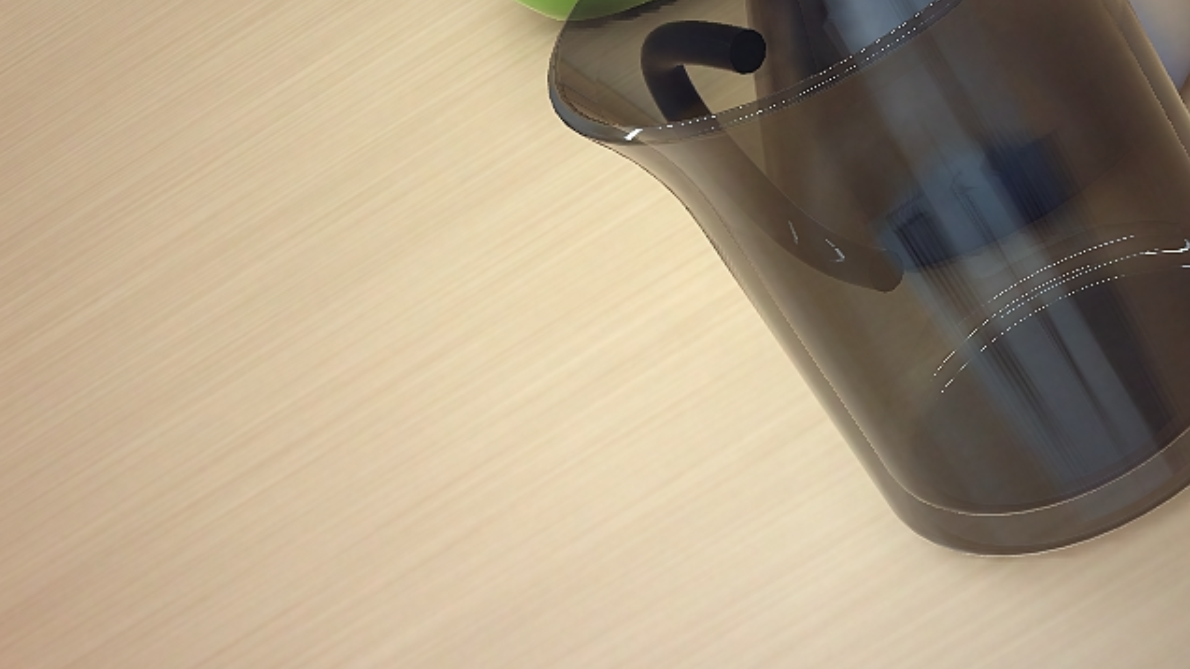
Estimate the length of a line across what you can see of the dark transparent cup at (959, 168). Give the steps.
Real size ≈ 4.8 cm
Edge pixels: (769, 329), (1137, 18)
Size in pixels = √((1137 - 769)² + (329 - 18)²) = 482 px
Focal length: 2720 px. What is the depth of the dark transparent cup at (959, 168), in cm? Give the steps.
Distance from the camera = focal length · real size / size in pixels = 2720 · 4.8 / 482 = 27.1 cm
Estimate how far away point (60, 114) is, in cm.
54.9
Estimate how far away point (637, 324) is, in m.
0.363
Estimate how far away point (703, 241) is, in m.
0.371
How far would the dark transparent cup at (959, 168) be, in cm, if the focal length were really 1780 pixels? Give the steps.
Distance from the camera = focal length · real size / size in pixels = 1780 · 4.8 / 482 = 17.7 cm
